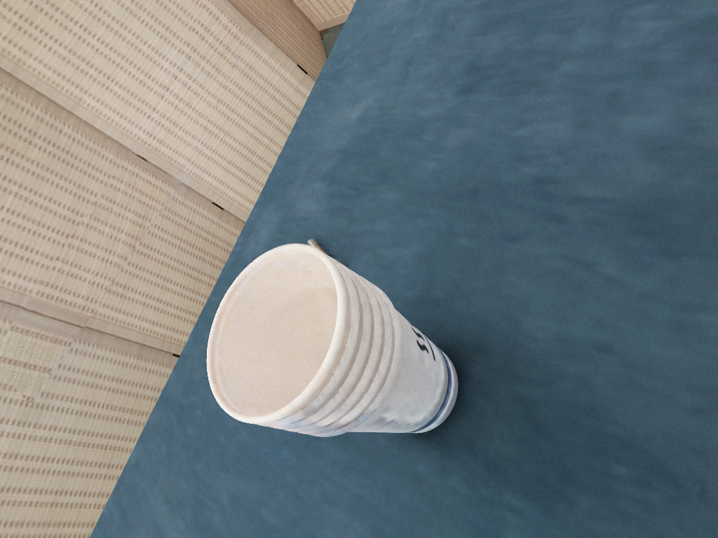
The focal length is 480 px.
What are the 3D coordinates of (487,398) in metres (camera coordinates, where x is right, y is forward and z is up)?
(0.069, 0.260, -0.069)

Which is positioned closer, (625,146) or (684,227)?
(684,227)

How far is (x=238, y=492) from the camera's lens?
336mm

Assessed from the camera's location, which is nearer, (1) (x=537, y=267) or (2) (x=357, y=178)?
(1) (x=537, y=267)

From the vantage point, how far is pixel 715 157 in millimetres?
239

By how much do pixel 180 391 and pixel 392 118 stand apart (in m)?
0.291

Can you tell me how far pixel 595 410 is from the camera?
22.8 centimetres

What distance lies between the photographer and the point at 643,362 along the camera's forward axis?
22.4 cm

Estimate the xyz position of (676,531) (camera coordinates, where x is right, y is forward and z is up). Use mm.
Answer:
(128, 195, -105)

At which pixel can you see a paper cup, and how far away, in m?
[251, 377], 0.221 m

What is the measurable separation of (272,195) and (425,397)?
0.893 feet

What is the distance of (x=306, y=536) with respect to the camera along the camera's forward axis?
292mm

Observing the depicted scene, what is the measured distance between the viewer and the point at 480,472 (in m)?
0.247

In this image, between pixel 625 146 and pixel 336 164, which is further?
pixel 336 164

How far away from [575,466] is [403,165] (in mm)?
229

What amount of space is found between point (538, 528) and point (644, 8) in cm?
30.1

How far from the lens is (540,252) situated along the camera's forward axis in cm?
27.3

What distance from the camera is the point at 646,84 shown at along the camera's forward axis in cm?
27.5
